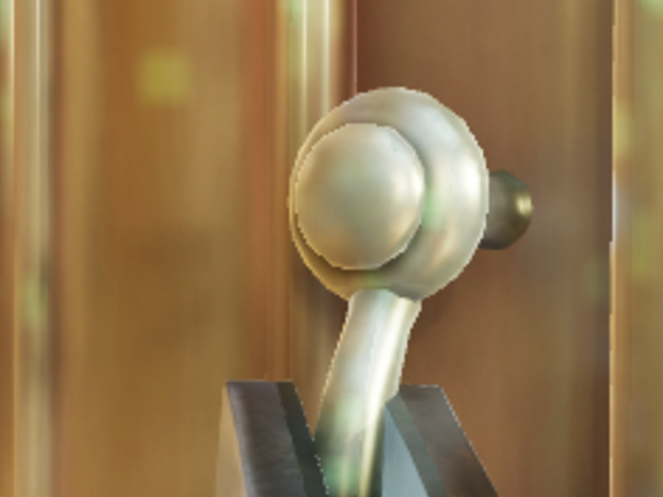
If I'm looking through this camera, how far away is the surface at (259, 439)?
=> 153 mm
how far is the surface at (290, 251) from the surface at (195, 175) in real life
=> 17 mm
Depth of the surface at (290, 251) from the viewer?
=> 193 mm
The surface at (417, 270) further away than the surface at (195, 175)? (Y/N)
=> N
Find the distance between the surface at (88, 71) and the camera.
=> 211 mm
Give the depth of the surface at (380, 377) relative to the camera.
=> 164 mm
